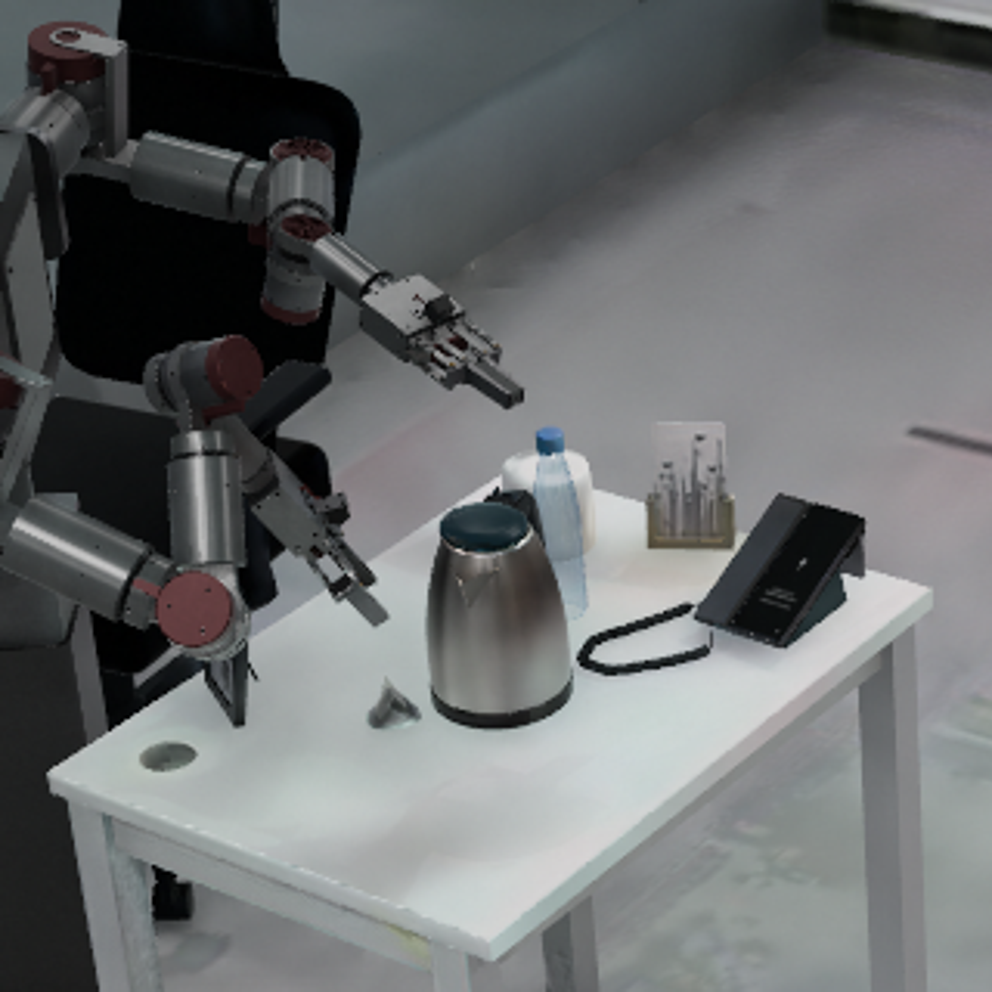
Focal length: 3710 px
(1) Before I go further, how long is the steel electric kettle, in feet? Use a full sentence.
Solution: The overall length of the steel electric kettle works out to 0.8 feet.
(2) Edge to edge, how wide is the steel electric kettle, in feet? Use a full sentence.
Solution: The real-world width of the steel electric kettle is close to 0.5 feet.
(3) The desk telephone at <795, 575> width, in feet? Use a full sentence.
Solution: From the image, the width of the desk telephone at <795, 575> is estimated at 0.3 feet.
